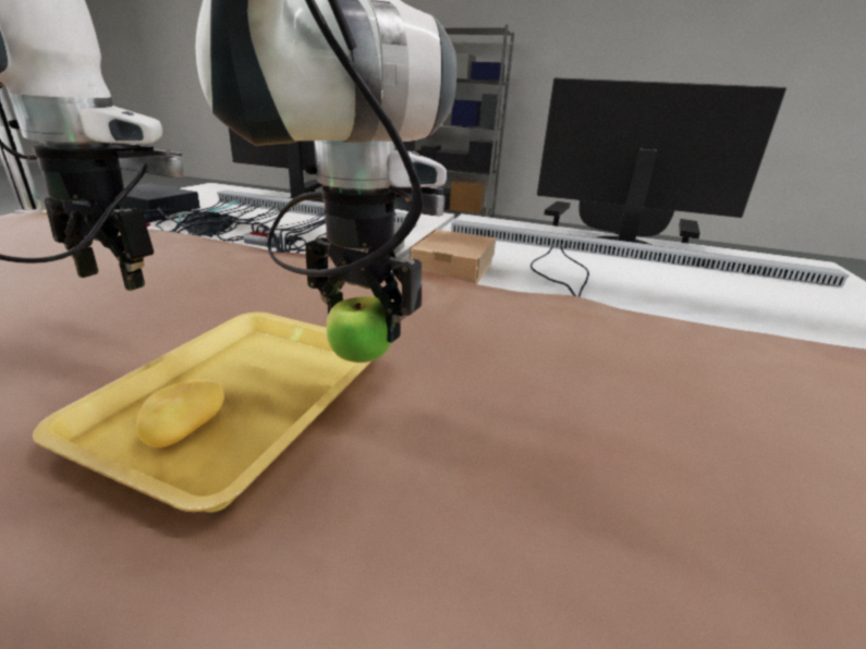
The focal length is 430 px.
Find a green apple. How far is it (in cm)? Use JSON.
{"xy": [363, 321], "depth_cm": 47.3}
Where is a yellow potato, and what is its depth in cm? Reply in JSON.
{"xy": [182, 400], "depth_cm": 47.1}
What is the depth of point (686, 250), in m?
1.227
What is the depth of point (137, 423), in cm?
45.7
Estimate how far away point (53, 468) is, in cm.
44.5
